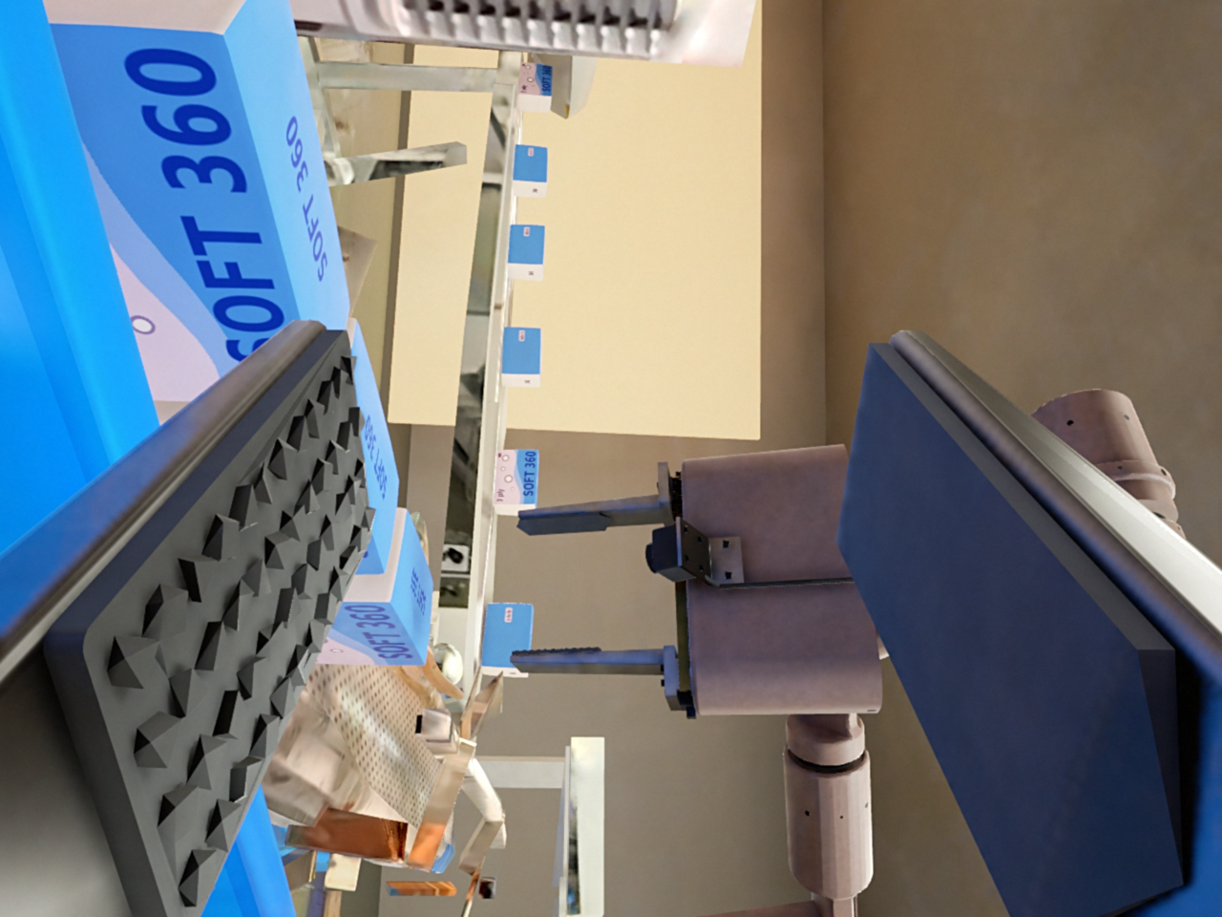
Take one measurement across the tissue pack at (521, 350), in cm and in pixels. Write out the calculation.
Actual size ≈ 14.3 cm
Edge pixels: (521, 326), (521, 386)
Size in the image = 386 − 326 = 60 px
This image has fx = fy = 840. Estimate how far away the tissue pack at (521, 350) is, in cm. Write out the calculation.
Distance = focal length × actual size / size in the image = 840 × 14.3 / 60 = 200.2 cm
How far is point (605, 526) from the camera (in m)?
0.513
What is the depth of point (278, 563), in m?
0.065
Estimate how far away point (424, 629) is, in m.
0.527
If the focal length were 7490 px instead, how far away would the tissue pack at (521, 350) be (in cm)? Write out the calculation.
Distance = focal length × actual size / size in the image = 7490 × 14.3 / 60 = 1785.1 cm
